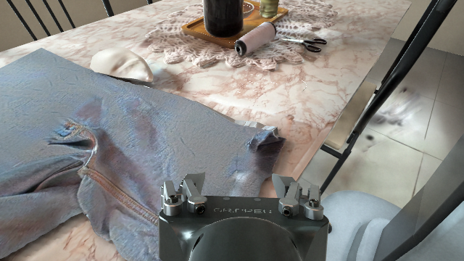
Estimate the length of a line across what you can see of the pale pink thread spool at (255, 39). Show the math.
Physical span ≈ 4.5 cm
Edges: (250, 31), (260, 46)
Span in the image = √((260 − 250)² + (46 − 31)²) = 18 px
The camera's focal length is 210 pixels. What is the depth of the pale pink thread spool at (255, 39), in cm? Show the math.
Distance from the camera = focal length × physical span / span in the image = 210 × 4.5 / 18 = 52.5 cm
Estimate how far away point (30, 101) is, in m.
0.43
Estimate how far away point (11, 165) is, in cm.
32.4
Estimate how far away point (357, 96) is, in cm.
96.9
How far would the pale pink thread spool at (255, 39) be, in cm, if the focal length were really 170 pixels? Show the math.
Distance from the camera = focal length × physical span / span in the image = 170 × 4.5 / 18 = 42.5 cm
